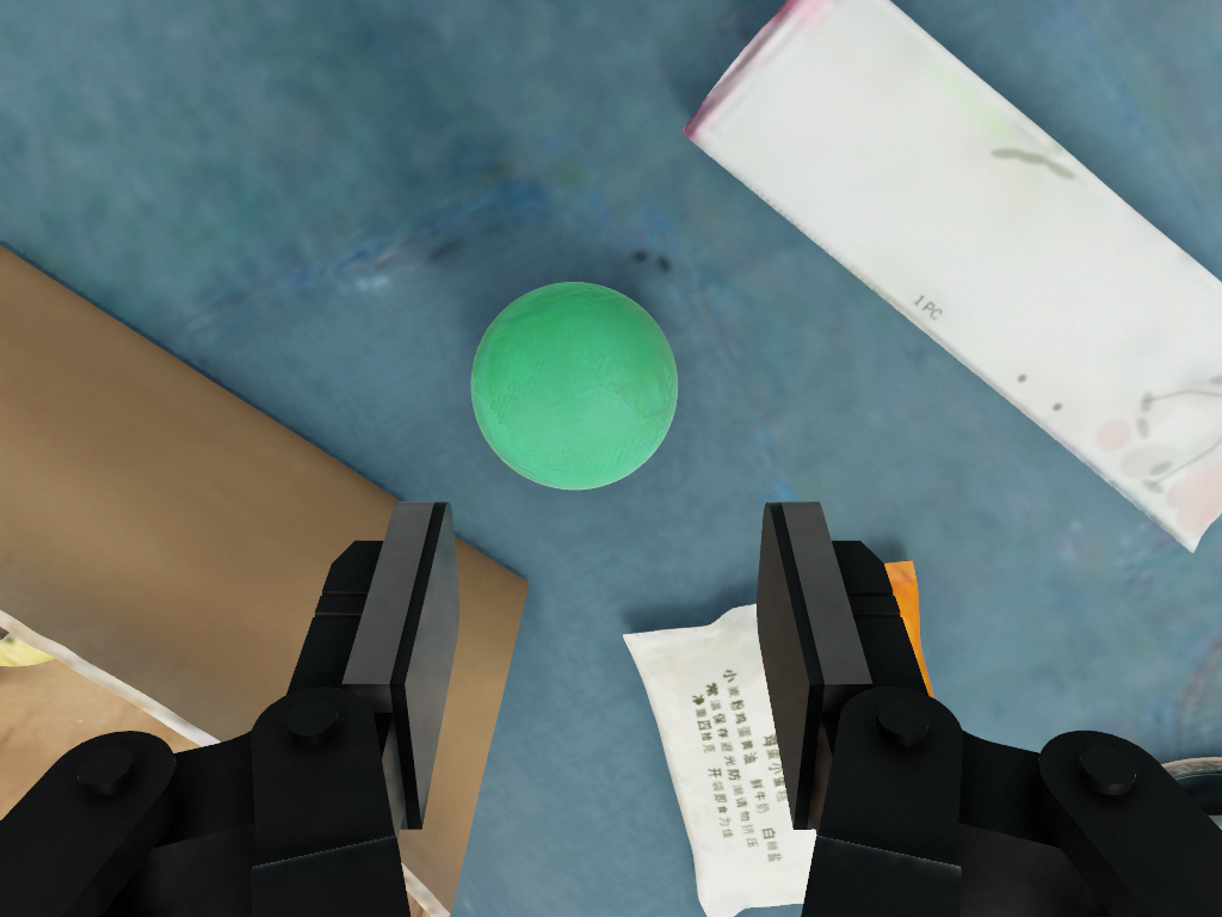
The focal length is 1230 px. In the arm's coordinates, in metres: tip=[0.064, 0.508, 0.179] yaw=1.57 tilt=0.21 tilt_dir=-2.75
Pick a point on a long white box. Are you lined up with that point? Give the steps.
Long white box: at (824, 79)
Going straight down, the gripper lands at: (670, 233)
Offset right in the picture ~ 0.041 m
Offset up in the picture ~ 0.050 m
Picture right, in the arm's axes = (cos(yaw), sin(yaw)) = (cos(1.57), sin(1.57)) = (0.001, 1.000)
Picture up, in the arm's axes = (-sin(yaw), cos(yaw)) = (-1.000, 0.001)
Move = offset right * picture right + offset up * picture up = 0.041 * (0.001, 1.000) + 0.050 * (-1.000, 0.001) = (-0.050, 0.041) m
Goal = tip + move = (0.064, 0.508) + (-0.050, 0.041) = (0.014, 0.549) m
Length of the move = sqrt((-0.050)**2 + 0.041**2) = 0.065 m
Lined up (within 0.02 m)? 0.065 >= 0.02, so no
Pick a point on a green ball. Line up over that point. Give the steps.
Green ball: at (580, 365)
Going straight down, the gripper lands at: (670, 233)
Offset right in the picture ~ -0.022 m
Offset up in the picture ~ -0.026 m
Picture right, in the arm's axes = (cos(yaw), sin(yaw)) = (cos(1.57), sin(1.57)) = (0.001, 1.000)
Picture up, in the arm's axes = (-sin(yaw), cos(yaw)) = (-1.000, 0.001)
Move = offset right * picture right + offset up * picture up = -0.022 * (0.001, 1.000) + (-0.026) * (-1.000, 0.001) = (0.026, -0.022) m
Goal = tip + move = (0.064, 0.508) + (0.026, -0.022) = (0.090, 0.486) m
Length of the move = sqrt(0.026**2 + (-0.022)**2) = 0.034 m
Lined up to begin with (within 0.02 m)? 0.034 >= 0.02, so no
